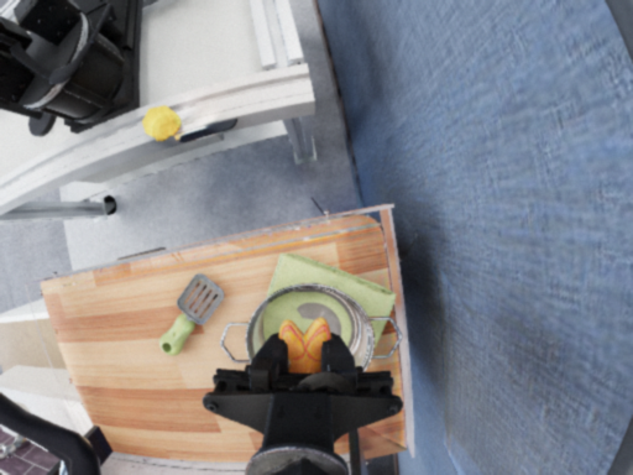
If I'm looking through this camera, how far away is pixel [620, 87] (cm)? 6.0 cm.
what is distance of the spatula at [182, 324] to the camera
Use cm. 24.7 cm.
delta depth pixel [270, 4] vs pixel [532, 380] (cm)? 10.6 cm.
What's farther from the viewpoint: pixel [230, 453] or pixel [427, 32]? Pixel [230, 453].
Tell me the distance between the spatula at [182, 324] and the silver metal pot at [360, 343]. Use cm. 15.8 cm.
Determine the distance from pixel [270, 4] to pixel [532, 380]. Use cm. 39.7 cm.
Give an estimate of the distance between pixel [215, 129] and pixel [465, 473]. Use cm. 46.1 cm.
